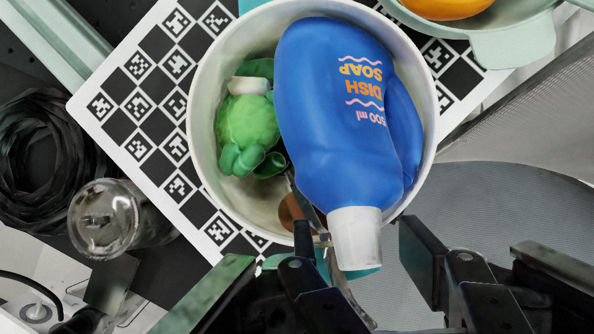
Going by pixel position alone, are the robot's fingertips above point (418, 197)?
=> No.
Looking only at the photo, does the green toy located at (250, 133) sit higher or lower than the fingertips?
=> The green toy located at (250, 133) is higher in the photo.
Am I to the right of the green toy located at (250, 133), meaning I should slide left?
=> Yes
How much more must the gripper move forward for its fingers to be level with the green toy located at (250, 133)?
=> Close to 47mm.
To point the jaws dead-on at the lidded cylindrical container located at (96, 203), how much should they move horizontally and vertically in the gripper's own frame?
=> You'd move 158mm left and 13mm down.
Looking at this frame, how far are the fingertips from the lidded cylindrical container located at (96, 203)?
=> My estimate: 177mm.
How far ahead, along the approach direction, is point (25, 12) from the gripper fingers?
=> 151mm forward.
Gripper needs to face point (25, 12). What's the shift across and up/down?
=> 243mm left and 123mm up.
